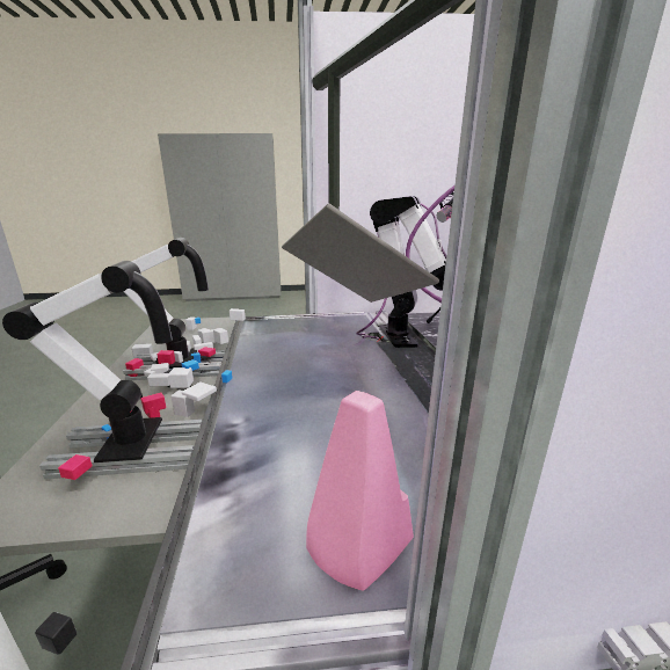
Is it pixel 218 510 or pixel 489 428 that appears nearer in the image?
pixel 489 428

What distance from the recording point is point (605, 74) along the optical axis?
0.156 meters

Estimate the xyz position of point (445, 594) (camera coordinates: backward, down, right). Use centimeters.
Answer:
(-24.0, 16.7, 7.1)

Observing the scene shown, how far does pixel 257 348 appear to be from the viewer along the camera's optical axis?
114.1 cm

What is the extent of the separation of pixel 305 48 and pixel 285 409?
109.0 cm

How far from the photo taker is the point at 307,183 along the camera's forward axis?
4.384ft

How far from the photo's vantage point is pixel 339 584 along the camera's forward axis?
424 millimetres

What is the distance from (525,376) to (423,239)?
956mm

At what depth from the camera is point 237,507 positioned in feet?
1.756

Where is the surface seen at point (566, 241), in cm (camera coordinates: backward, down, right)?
(-17.6, -3.9, 9.9)

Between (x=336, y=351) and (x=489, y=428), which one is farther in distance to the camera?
(x=336, y=351)

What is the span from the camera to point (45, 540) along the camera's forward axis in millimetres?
506

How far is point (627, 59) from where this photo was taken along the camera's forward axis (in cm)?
14.9

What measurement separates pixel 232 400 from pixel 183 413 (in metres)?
0.109

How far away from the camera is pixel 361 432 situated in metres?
0.399

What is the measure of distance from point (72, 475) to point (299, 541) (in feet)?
1.279

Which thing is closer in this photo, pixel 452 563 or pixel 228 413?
pixel 452 563

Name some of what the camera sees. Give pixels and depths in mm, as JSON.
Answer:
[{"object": "pink metronome", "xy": [363, 494], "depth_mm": 400}]
